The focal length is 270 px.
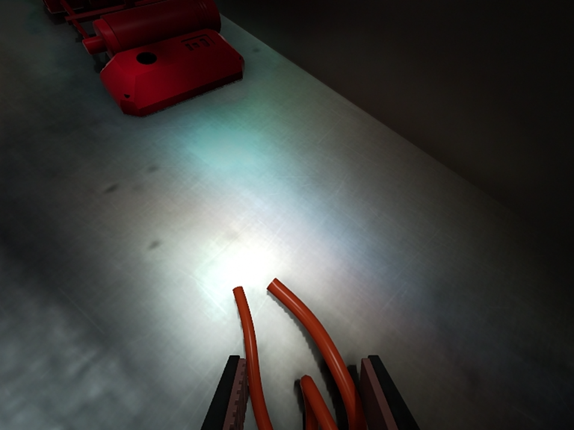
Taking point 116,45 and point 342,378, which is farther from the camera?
point 116,45

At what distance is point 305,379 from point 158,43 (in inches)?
8.29

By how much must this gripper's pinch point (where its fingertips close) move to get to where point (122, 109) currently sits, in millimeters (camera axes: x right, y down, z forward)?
(-110, -133, 55)

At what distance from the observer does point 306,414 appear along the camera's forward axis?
0.362ft

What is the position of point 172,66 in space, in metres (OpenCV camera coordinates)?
(-0.073, -0.094, 0.168)

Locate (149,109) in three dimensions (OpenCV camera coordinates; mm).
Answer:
(-88, -68, 170)

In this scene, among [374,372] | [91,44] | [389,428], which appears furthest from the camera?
[91,44]

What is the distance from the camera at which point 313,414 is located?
109 millimetres

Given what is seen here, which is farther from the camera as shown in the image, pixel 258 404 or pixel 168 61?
pixel 168 61

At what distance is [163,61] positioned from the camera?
0.547 ft

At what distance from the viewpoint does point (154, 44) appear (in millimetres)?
172

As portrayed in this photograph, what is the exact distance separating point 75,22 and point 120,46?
1.69 inches

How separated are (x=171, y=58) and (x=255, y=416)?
0.656 ft

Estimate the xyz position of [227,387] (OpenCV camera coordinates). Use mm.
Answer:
(-21, 60, 92)

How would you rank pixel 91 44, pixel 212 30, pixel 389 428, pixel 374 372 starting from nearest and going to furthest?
pixel 389 428 → pixel 374 372 → pixel 91 44 → pixel 212 30

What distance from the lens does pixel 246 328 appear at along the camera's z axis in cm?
11.5

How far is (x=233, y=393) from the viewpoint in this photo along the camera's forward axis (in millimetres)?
91

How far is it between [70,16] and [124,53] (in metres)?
0.059

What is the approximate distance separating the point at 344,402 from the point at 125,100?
0.197 metres

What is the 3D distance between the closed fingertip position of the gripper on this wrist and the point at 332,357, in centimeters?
1.4

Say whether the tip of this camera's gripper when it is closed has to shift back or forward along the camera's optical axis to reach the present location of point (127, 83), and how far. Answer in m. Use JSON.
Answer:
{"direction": "forward", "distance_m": 0.048}

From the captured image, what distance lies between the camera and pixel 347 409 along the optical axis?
4.16 inches

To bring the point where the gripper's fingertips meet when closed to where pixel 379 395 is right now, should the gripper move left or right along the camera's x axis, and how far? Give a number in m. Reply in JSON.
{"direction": "right", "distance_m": 0.024}

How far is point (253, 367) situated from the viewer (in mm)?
108

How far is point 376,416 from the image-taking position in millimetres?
89

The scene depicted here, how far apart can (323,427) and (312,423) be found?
0.062 ft

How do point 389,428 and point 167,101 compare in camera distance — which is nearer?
point 389,428
